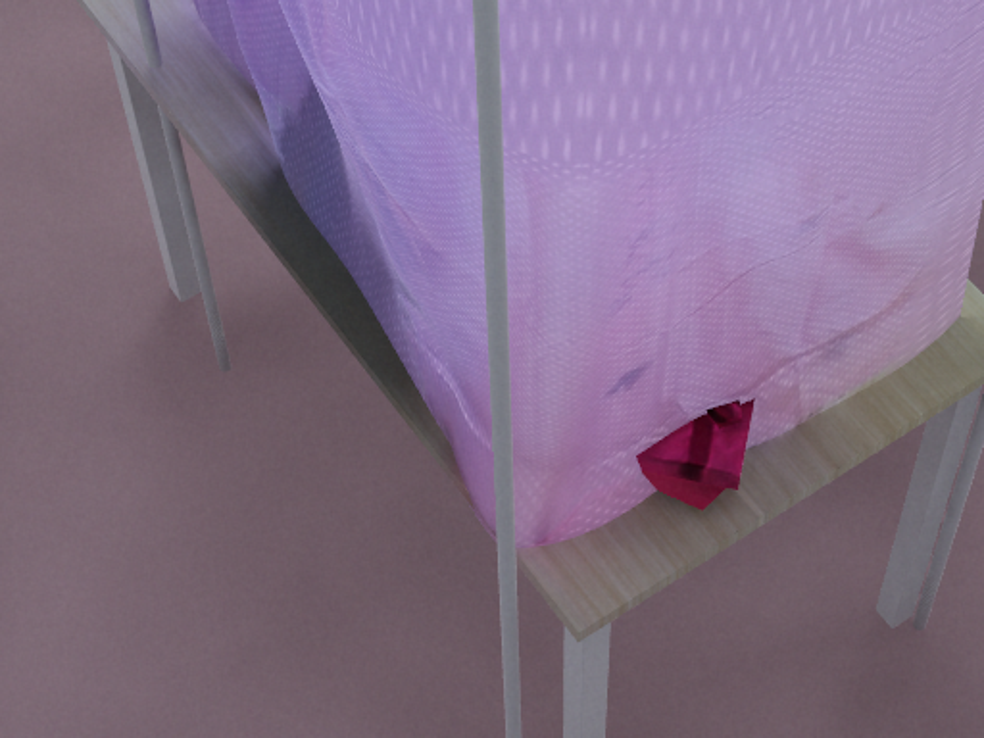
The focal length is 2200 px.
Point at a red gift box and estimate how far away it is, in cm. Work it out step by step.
Pixel: (708, 454)
Edge pixels: (690, 423), (733, 490)
Size in pixels = √((733 - 690)² + (490 - 423)²) = 80 px
Actual size ≈ 9.0 cm
Distance = focal length · actual size / size in pixels = 2200 · 9.0 / 80 = 247.5 cm
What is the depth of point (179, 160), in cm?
307.2
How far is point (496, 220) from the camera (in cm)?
187.6
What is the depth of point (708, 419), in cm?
248.3
